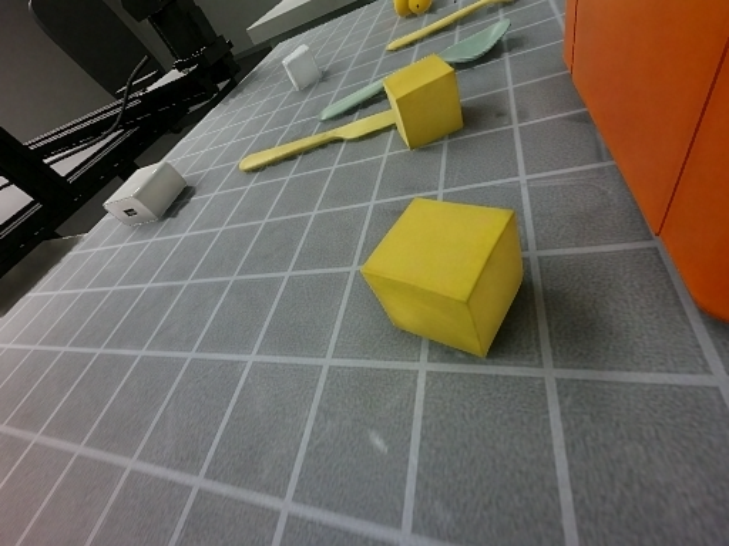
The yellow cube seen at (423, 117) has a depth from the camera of 19.1 cm.
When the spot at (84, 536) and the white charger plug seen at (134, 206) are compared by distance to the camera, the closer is the spot at (84, 536).
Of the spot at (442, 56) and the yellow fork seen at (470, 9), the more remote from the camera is the yellow fork seen at (470, 9).
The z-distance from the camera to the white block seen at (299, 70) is 35.9 cm.
